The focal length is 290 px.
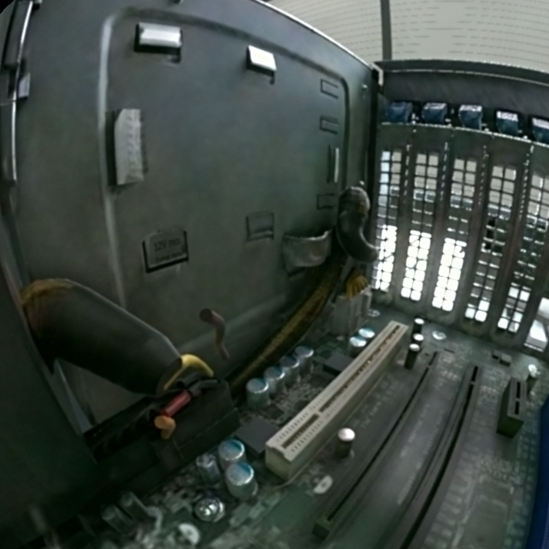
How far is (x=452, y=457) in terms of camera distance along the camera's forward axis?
0.06 metres

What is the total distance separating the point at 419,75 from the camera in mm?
126

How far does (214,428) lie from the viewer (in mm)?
77

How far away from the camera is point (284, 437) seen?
0.222ft

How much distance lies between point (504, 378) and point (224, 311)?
12.7cm

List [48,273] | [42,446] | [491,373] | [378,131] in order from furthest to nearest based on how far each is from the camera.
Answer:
[378,131] → [491,373] → [48,273] → [42,446]

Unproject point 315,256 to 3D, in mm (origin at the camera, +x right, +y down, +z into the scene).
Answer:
(16, -7, 114)

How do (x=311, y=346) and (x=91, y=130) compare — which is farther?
(x=311, y=346)

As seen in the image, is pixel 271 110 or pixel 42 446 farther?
pixel 271 110

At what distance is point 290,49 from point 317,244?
81mm

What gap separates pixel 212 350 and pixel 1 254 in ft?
0.25

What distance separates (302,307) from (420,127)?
111 mm

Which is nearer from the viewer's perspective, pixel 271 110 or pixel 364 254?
pixel 271 110

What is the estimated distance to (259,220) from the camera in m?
0.10

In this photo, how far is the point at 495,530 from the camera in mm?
37

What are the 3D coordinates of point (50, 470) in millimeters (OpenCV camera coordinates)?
(-42, 33, 32)

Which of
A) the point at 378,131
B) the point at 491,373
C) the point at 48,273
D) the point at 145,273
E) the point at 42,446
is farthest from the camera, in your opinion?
the point at 378,131

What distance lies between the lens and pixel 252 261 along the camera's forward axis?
0.345ft

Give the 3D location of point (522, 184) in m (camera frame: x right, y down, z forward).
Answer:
(0.114, -0.046, 0.094)

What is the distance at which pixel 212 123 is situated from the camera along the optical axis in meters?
0.08

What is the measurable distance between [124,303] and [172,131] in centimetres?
4.8

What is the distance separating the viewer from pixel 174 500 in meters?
0.06
